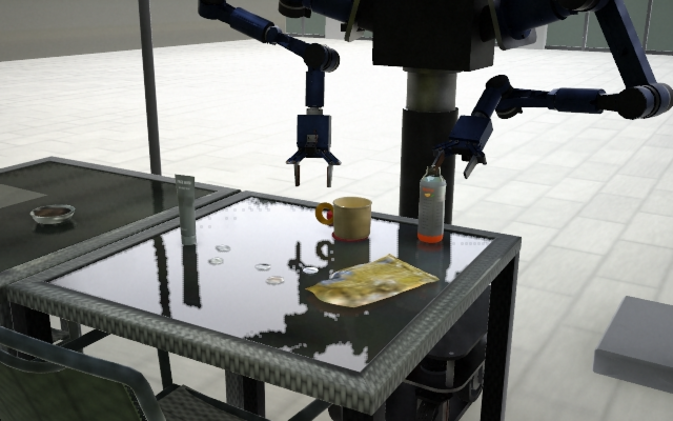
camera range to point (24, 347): 0.88m
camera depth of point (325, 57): 1.74m
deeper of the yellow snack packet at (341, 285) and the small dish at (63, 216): The small dish
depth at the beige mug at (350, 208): 1.61m
